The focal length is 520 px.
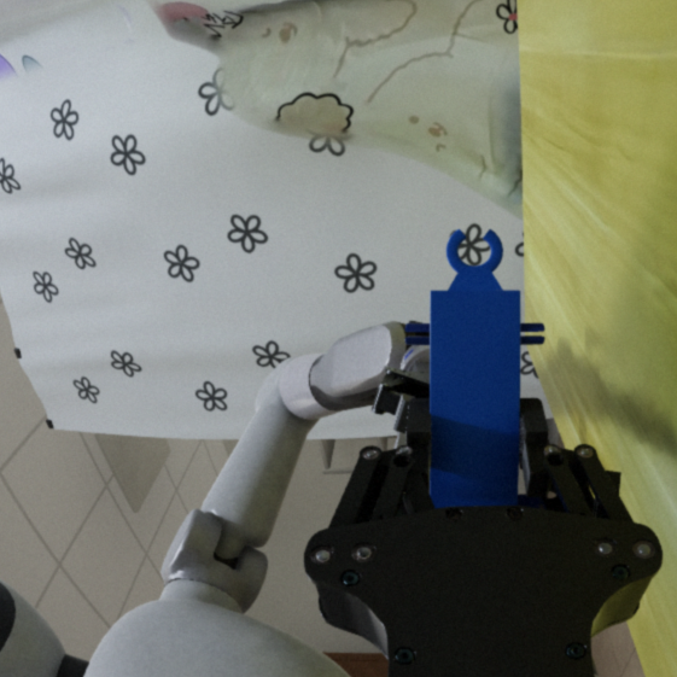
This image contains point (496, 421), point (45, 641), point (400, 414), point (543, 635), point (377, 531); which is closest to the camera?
point (543, 635)

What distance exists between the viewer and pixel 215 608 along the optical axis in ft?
1.65

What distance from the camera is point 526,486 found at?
15.3 centimetres

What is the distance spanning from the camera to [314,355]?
0.72 metres

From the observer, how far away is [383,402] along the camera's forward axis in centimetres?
30.3

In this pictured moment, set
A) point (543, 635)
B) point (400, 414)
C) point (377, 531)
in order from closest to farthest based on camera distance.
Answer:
point (543, 635), point (377, 531), point (400, 414)

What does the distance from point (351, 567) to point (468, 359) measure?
0.08 meters

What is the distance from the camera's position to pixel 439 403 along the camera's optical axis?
171 millimetres

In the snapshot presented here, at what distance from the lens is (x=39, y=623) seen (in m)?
0.47

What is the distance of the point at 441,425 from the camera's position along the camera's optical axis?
0.17 metres

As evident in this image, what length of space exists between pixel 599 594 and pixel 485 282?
10.5 cm

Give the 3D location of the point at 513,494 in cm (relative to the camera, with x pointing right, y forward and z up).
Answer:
(5.8, 16.7, -5.5)

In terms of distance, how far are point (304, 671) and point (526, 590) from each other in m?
0.41

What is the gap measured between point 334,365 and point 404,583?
48.1 centimetres

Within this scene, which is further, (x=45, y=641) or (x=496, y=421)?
(x=45, y=641)

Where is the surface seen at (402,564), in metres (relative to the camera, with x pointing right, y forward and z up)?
(0.014, 0.120, -0.056)

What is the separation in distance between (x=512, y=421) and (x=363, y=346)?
37.7 centimetres

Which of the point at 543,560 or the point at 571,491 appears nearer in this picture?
the point at 543,560

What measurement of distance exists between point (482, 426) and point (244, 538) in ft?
1.85

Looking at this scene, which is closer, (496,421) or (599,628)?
(599,628)

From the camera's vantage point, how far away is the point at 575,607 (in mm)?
100

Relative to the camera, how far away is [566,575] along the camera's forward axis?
0.11m

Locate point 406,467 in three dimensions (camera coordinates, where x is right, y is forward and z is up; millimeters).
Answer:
(19, 153, -39)
